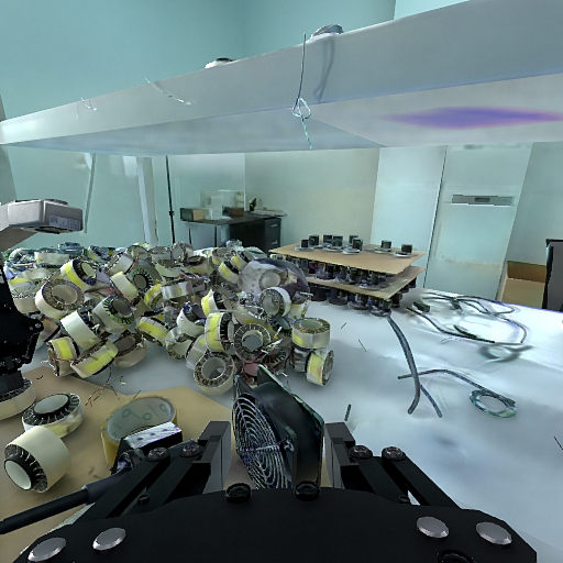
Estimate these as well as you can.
[request] Quick one: depth of the black fan at [291, 433]?
(A) 0.594 m
(B) 0.282 m
[reply] B
[request] Who is nearer to the camera, pixel [452, 92] or the stator at [35, 466]?
(A) pixel [452, 92]
(B) the stator at [35, 466]
[reply] A
[request] Does pixel [360, 395] fall at a range of less than 0.79 m from the camera?
(A) Yes
(B) No
[reply] A
[request] Say the depth of pixel [387, 122].
(A) 0.854 m
(B) 1.819 m
(C) 0.401 m
(D) 0.188 m
[reply] C
[request] What's the range from the camera to pixel [135, 430]?
(A) 0.200 m
(B) 0.431 m
[reply] B
